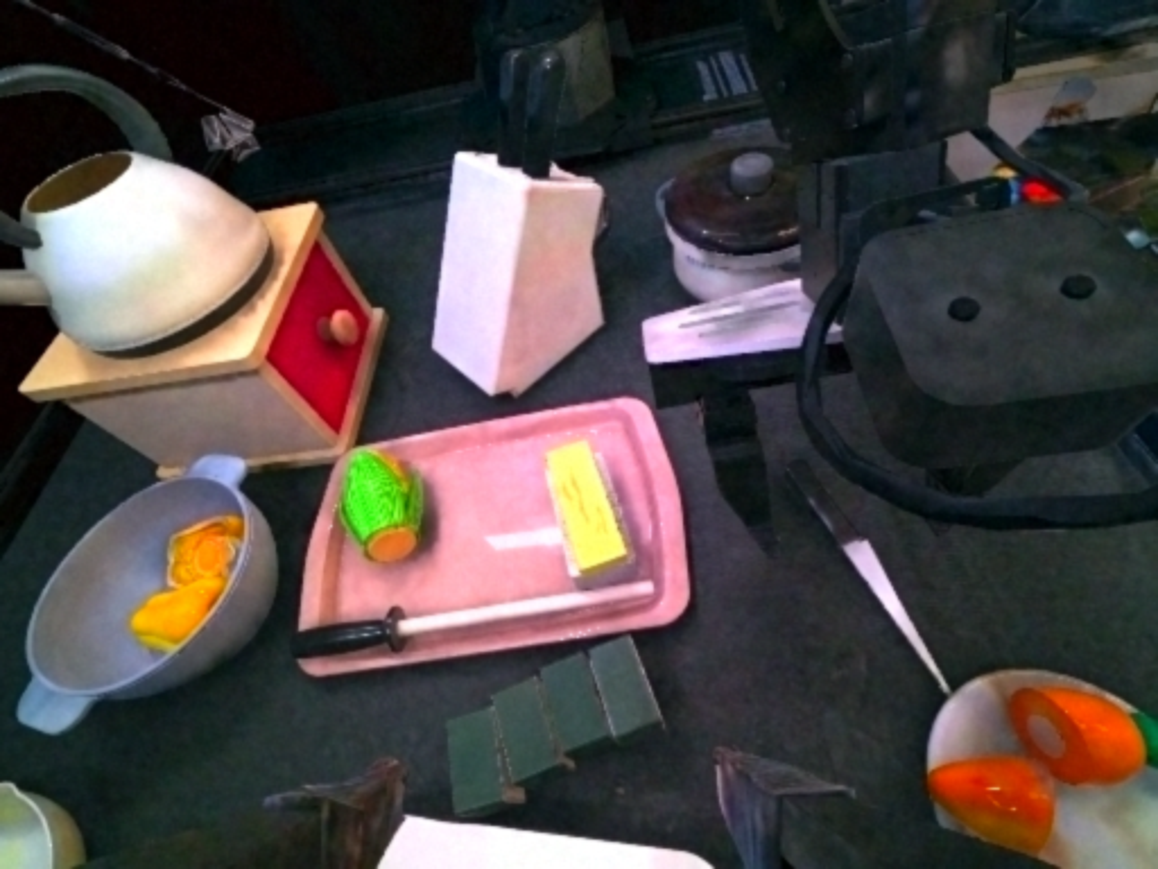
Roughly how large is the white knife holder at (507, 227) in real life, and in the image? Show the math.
True span: about 13.3 cm
Edges: (510, 391), (535, 181)
Span in pixels = sqrt((535 - 510)^2 + (391 - 181)^2) = 211 px
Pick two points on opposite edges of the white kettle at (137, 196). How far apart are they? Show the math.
True span: about 13.5 cm
Edges: (137, 102), (137, 359)
Span in pixels = 359 - 102 = 257 px
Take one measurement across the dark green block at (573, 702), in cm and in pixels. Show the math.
True span: about 4.7 cm
Edges: (558, 659), (594, 758)
Span in pixels = sqrt((594 - 558)^2 + (758 - 659)^2) = 105 px
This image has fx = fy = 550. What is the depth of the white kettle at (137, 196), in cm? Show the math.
Distance = focal length * true span / span in pixels = 550 * 13.5 / 257 = 28.9 cm
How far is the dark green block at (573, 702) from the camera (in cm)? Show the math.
Distance = focal length * true span / span in pixels = 550 * 4.7 / 105 = 24.6 cm
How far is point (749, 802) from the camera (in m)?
0.101
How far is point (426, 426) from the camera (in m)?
0.392
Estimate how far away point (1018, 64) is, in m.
0.512
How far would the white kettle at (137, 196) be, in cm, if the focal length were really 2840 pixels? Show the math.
Distance = focal length * true span / span in pixels = 2840 * 13.5 / 257 = 149.2 cm
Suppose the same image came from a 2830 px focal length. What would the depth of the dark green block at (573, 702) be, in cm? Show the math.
Distance = focal length * true span / span in pixels = 2830 * 4.7 / 105 = 126.7 cm
